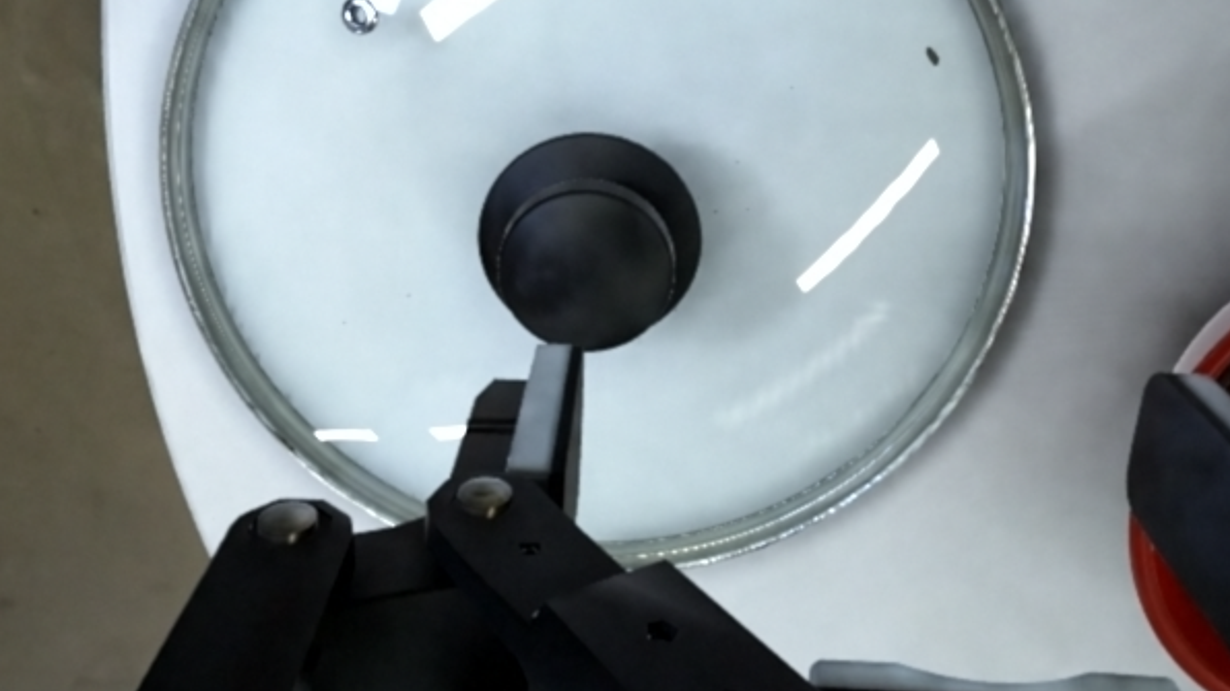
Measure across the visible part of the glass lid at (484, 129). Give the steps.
Actual span ≈ 24.3 cm
Opposite edges: (169, 69), (1029, 234)
Apparent span = √((1029 - 169)² + (234 - 69)²) = 876 px
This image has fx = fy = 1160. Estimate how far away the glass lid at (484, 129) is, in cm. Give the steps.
Depth = focal length × actual span / apparent span = 1160 × 24.3 / 876 = 32.2 cm
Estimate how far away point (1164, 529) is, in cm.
14.9
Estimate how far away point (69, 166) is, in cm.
112.3
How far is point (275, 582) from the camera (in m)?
0.102
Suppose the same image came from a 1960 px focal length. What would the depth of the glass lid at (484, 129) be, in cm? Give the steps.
Depth = focal length × actual span / apparent span = 1960 × 24.3 / 876 = 54.4 cm
